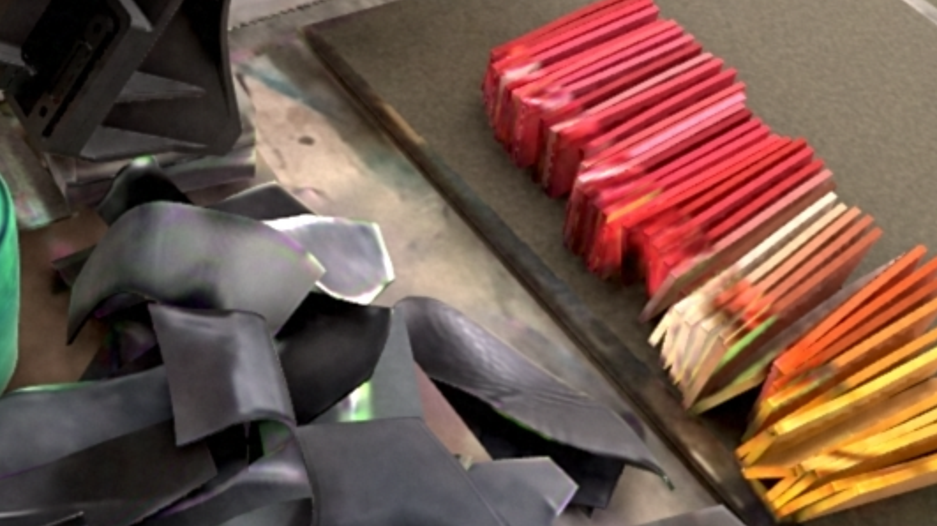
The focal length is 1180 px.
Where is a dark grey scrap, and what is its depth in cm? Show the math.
Position in the image: (207, 369)
Edges: (169, 388), (280, 365)
Apparent size = √((280 − 169)² + (388 − 365)²) = 113 px
Physical size ≈ 3.1 cm
Depth = focal length × physical size ÷ apparent size = 1180 × 3.1 ÷ 113 = 32.4 cm
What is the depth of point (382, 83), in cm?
53.2
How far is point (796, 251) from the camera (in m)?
0.45
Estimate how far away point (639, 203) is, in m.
0.46
